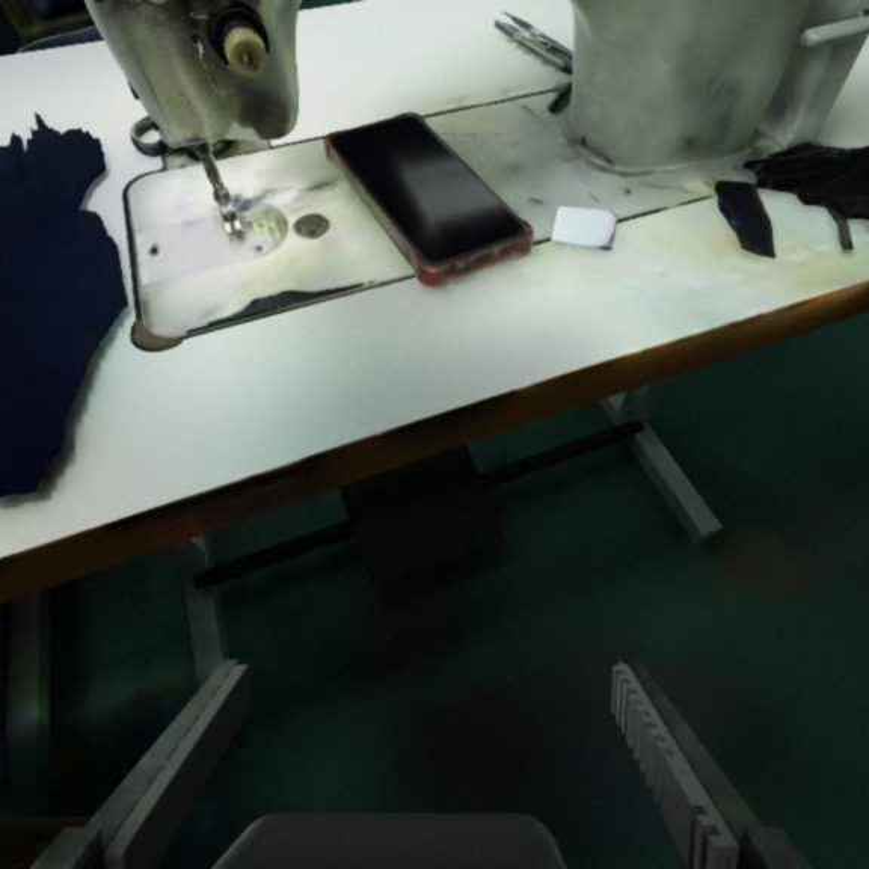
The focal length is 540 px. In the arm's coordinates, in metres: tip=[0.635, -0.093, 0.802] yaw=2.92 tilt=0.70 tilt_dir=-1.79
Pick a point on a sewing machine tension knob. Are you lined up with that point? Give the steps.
Sewing machine tension knob: at (246, 42)
Where the gripper would land if lowered vertically: (443, 772)
Offset right in the picture: about -0.085 m
Offset up in the picture: about 0.253 m
Picture right, in the arm's axes = (cos(yaw), sin(yaw)) = (cos(2.92), sin(2.92)) = (-0.976, 0.220)
Picture up, in the arm's axes = (-sin(yaw), cos(yaw)) = (-0.220, -0.976)
Move = offset right * picture right + offset up * picture up = -0.085 * (-0.976, 0.220) + 0.253 * (-0.220, -0.976) = (0.027, -0.266) m
Goal = tip + move = (0.635, -0.093) + (0.027, -0.266) = (0.662, -0.359) m
Distance to move = sqrt(0.027^2 + (-0.266)^2) = 0.267 m
Lined up (within 0.02 m)? 0.267 >= 0.02, so no
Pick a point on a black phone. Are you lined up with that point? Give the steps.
Black phone: at (432, 225)
Where the gripper would land if lowered vertically: (443, 772)
Offset right in the picture: about -0.005 m
Offset up in the picture: about 0.284 m
Picture right, in the arm's axes = (cos(yaw), sin(yaw)) = (cos(2.92), sin(2.92)) = (-0.976, 0.220)
Picture up, in the arm's axes = (-sin(yaw), cos(yaw)) = (-0.220, -0.976)
Move = offset right * picture right + offset up * picture up = -0.005 * (-0.976, 0.220) + 0.284 * (-0.220, -0.976) = (-0.058, -0.278) m
Goal = tip + move = (0.635, -0.093) + (-0.058, -0.278) = (0.577, -0.371) m
Distance to move = sqrt((-0.058)^2 + (-0.278)^2) = 0.284 m
Lined up (within 0.02 m)? 0.284 >= 0.02, so no
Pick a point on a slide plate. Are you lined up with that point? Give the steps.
Slide plate: at (187, 237)
Where the gripper would land if lowered vertically: (443, 772)
Offset right in the picture: about -0.172 m
Offset up in the picture: about 0.290 m
Picture right, in the arm's axes = (cos(yaw), sin(yaw)) = (cos(2.92), sin(2.92)) = (-0.976, 0.220)
Picture up, in the arm's axes = (-sin(yaw), cos(yaw)) = (-0.220, -0.976)
Move = offset right * picture right + offset up * picture up = -0.172 * (-0.976, 0.220) + 0.290 * (-0.220, -0.976) = (0.104, -0.321) m
Goal = tip + move = (0.635, -0.093) + (0.104, -0.321) = (0.739, -0.414) m
Distance to move = sqrt(0.104^2 + (-0.321)^2) = 0.337 m
Lined up (within 0.02 m)? 0.337 >= 0.02, so no
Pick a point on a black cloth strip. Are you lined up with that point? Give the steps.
Black cloth strip: at (744, 224)
Where the gripper would land if lowered vertically: (443, 772)
Offset right in the picture: about 0.206 m
Offset up in the picture: about 0.300 m
Picture right, in the arm's axes = (cos(yaw), sin(yaw)) = (cos(2.92), sin(2.92)) = (-0.976, 0.220)
Picture up, in the arm's axes = (-sin(yaw), cos(yaw)) = (-0.220, -0.976)
Move = offset right * picture right + offset up * picture up = 0.206 * (-0.976, 0.220) + 0.300 * (-0.220, -0.976) = (-0.267, -0.247) m
Goal = tip + move = (0.635, -0.093) + (-0.267, -0.247) = (0.368, -0.340) m
Distance to move = sqrt((-0.267)^2 + (-0.247)^2) = 0.364 m
Lined up (within 0.02 m)? 0.364 >= 0.02, so no
